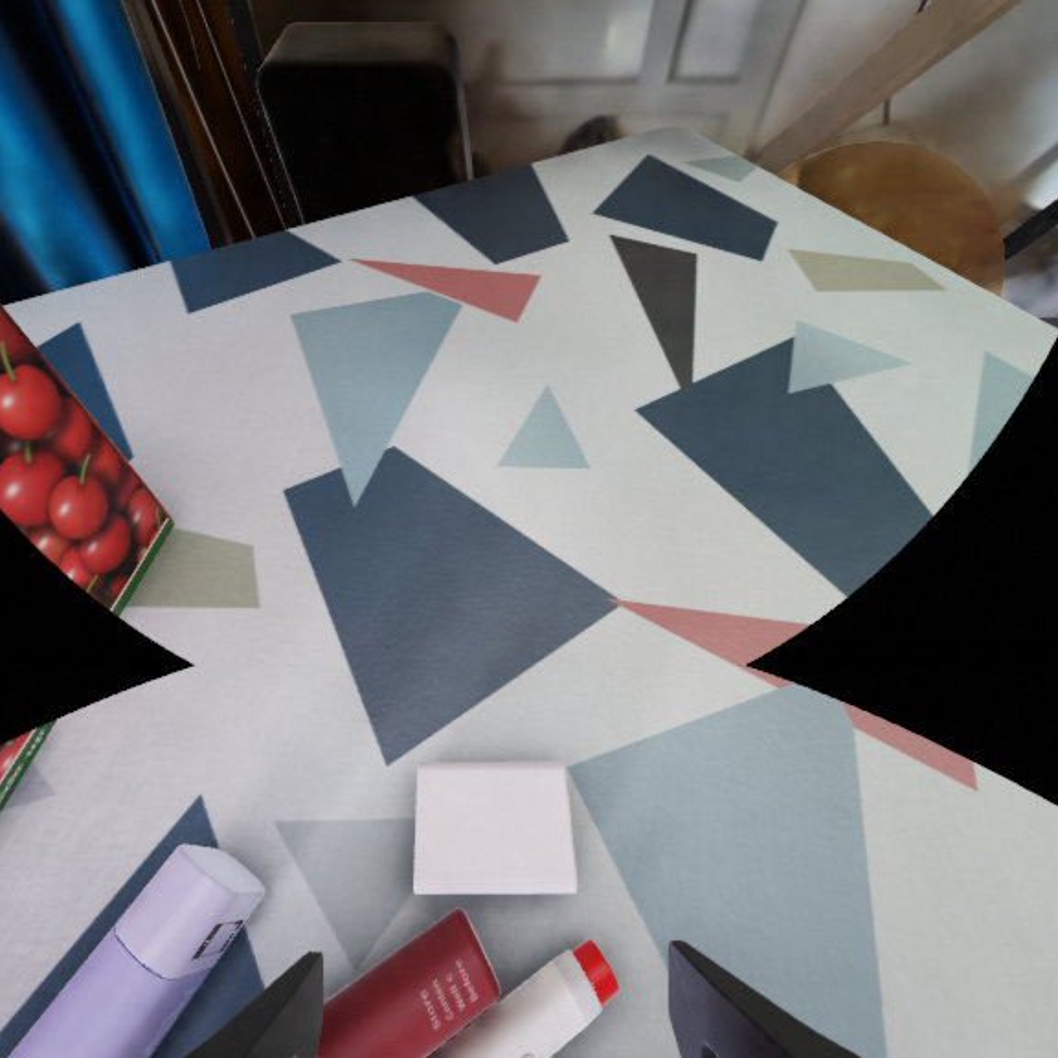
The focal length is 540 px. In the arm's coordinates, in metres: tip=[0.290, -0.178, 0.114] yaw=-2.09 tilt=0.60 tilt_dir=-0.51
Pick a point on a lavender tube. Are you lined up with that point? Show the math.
Lavender tube: at (188, 915)
Where the gripper would land if lowered vertically: (486, 947)
Error right in the image ≈ -0.073 m
Error up in the image ≈ 0.009 m
Image right, in the arm's axes = (cos(yaw), sin(yaw)) = (cos(-2.09), sin(-2.09)) = (-0.496, -0.868)
Image up, in the arm's axes = (-sin(yaw), cos(yaw)) = (0.868, -0.496)
Move = error right * image right + error up * image up = -0.073 * (-0.496, -0.868) + 0.009 * (0.868, -0.496) = (0.044, 0.059) m
Target = tip + move = (0.290, -0.178) + (0.044, 0.059) = (0.334, -0.119) m
Distance to move = sqrt(0.044^2 + 0.059^2) = 0.074 m
Lined up (within 0.02 m)? 0.074 >= 0.02, so no
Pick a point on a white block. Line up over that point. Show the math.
White block: at (509, 801)
Where the gripper would land if lowered vertically: (486, 947)
Error right in the image ≈ 0.007 m
Error up in the image ≈ 0.035 m
Image right, in the arm's axes = (cos(yaw), sin(yaw)) = (cos(-2.09), sin(-2.09)) = (-0.496, -0.868)
Image up, in the arm's axes = (-sin(yaw), cos(yaw)) = (0.868, -0.496)
Move = error right * image right + error up * image up = 0.007 * (-0.496, -0.868) + 0.035 * (0.868, -0.496) = (0.027, -0.023) m
Target = tip + move = (0.290, -0.178) + (0.027, -0.023) = (0.317, -0.201) m
Distance to move = sqrt(0.027^2 + (-0.023)^2) = 0.035 m
Lined up to begin with (within 0.02 m)? 0.035 >= 0.02, so no
